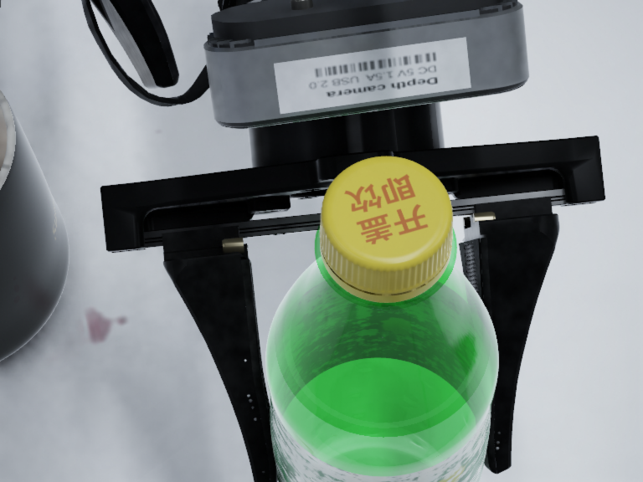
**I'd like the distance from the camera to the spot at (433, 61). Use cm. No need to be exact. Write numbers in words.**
forty-six centimetres

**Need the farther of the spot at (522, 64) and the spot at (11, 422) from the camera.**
the spot at (11, 422)

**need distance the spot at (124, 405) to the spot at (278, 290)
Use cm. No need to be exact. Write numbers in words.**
seven centimetres

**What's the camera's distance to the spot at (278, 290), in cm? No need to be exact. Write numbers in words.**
seventy-one centimetres

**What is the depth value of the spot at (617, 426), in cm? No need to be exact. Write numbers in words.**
sixty-eight centimetres

